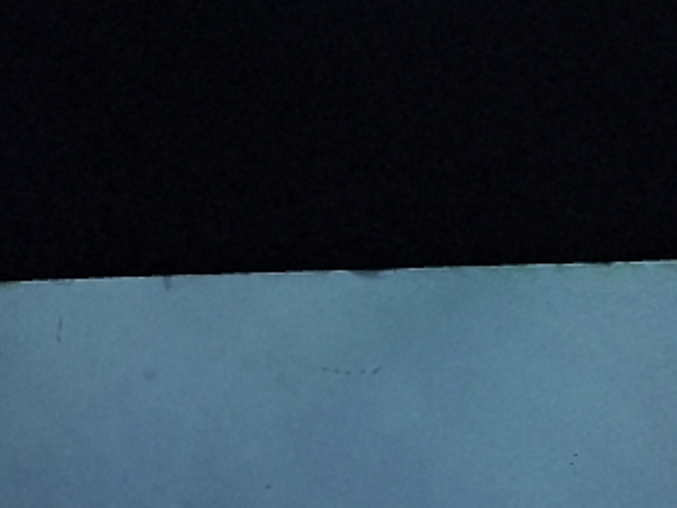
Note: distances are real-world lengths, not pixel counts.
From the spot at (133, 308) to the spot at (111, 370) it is 17 millimetres.
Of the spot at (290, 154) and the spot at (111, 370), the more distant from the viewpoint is the spot at (290, 154).
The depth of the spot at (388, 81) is 228 millimetres.
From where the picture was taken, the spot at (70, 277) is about 188 millimetres away.
